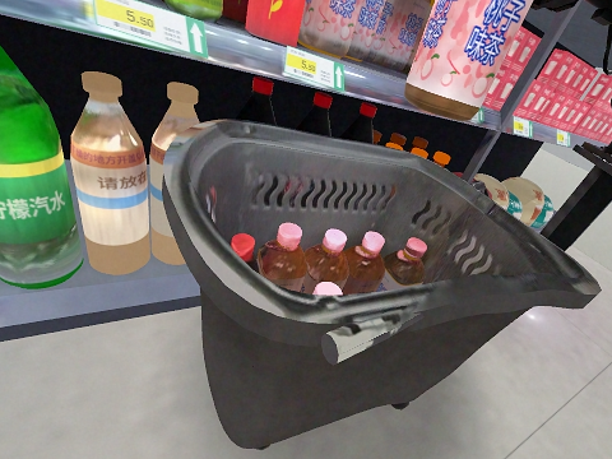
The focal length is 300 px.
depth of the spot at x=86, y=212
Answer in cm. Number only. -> 46
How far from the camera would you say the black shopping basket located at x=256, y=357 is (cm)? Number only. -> 28
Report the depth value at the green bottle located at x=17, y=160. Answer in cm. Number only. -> 38
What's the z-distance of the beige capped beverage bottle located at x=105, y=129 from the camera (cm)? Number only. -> 41
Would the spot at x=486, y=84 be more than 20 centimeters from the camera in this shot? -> Yes
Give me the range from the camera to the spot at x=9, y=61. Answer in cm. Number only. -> 36
